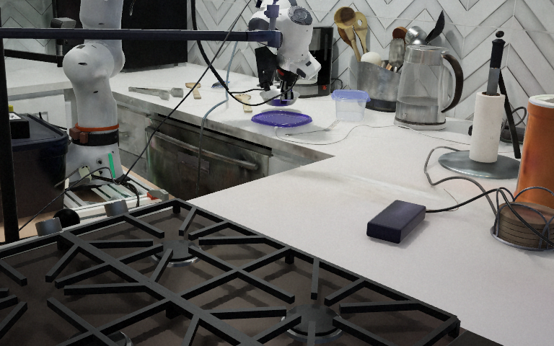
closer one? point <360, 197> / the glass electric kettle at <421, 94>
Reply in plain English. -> In this photo, of point <360, 197> and the glass electric kettle at <421, 94>, the one closer to the camera is point <360, 197>.
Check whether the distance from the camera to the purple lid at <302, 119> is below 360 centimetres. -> Yes.
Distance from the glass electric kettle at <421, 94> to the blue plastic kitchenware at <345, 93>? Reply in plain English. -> The distance separating the blue plastic kitchenware at <345, 93> and the glass electric kettle at <421, 94> is roughly 27 centimetres.
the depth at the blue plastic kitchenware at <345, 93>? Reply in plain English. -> Seen from the camera, the blue plastic kitchenware at <345, 93> lies at a depth of 203 centimetres.
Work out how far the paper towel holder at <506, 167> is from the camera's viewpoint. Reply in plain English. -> From the look of it, the paper towel holder at <506, 167> is 151 centimetres from the camera.
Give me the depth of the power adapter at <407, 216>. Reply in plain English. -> Along the camera's viewing axis, the power adapter at <407, 216> is 115 centimetres out.
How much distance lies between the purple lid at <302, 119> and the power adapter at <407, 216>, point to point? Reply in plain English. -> The distance separating the purple lid at <302, 119> and the power adapter at <407, 216> is roughly 86 centimetres.
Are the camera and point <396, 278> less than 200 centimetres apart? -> Yes.
